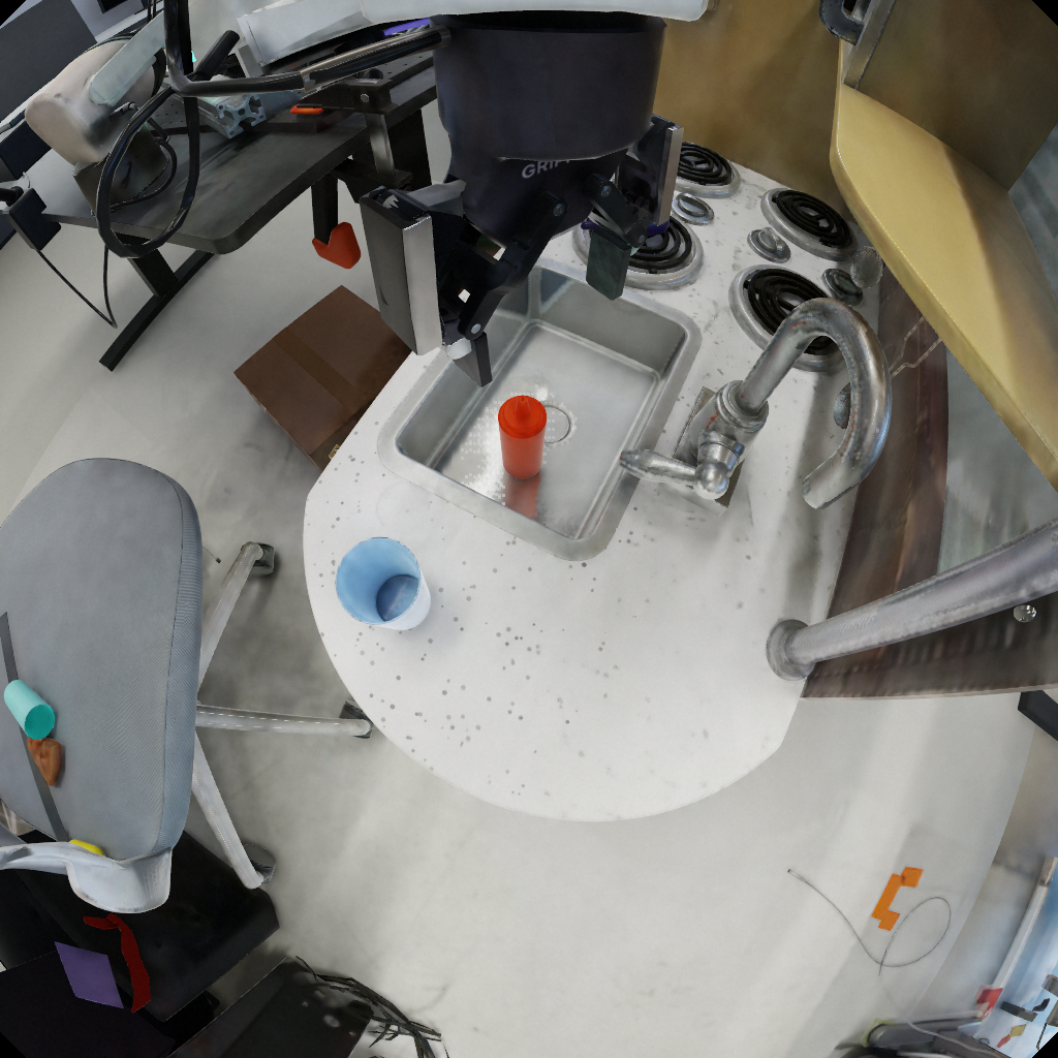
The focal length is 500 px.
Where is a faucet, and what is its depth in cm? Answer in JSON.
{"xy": [854, 444], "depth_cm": 18.0}
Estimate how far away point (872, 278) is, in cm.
34.8
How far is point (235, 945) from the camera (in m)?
0.52
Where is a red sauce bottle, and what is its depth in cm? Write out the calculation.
Position in the image: (526, 458)
Opposite edges: (500, 437), (544, 437)
Apparent size = 544 − 500 = 44 px
Actual size ≈ 3.2 cm
Distance = focal length × actual size ÷ apparent size = 500 × 3.2 ÷ 44 = 36.4 cm
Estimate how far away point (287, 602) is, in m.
0.87
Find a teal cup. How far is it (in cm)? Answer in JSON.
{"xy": [32, 721], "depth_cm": 35.4}
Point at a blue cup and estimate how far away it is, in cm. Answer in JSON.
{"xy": [383, 595], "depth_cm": 32.2}
